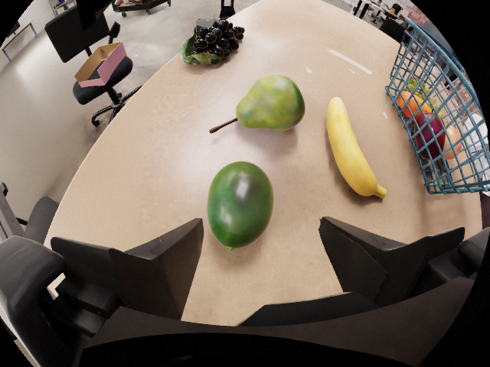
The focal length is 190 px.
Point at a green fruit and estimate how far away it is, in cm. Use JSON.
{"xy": [239, 209], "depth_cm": 13.8}
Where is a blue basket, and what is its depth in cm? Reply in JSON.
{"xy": [458, 166], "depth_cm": 14.9}
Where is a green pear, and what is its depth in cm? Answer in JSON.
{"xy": [276, 110], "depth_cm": 18.5}
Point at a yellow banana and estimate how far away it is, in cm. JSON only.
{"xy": [341, 126], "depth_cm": 20.8}
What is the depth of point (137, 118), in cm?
22.4
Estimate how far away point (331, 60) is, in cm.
32.2
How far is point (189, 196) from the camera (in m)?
0.197
